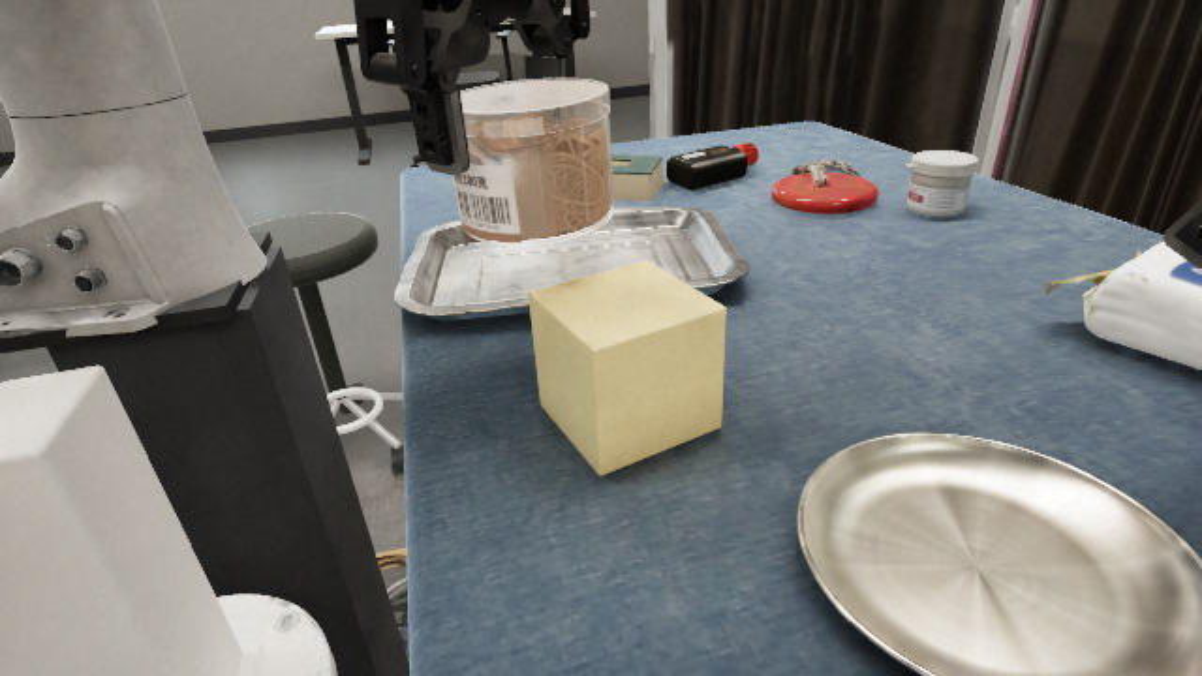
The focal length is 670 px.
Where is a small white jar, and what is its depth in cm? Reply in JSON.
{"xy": [932, 196], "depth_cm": 57.7}
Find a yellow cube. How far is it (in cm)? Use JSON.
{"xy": [603, 363], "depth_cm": 28.4}
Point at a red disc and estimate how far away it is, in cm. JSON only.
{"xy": [812, 194], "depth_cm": 61.6}
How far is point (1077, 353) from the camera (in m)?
0.380
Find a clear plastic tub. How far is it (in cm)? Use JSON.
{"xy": [568, 201], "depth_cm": 31.6}
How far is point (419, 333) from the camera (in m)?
0.449
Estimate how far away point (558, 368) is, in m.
0.322
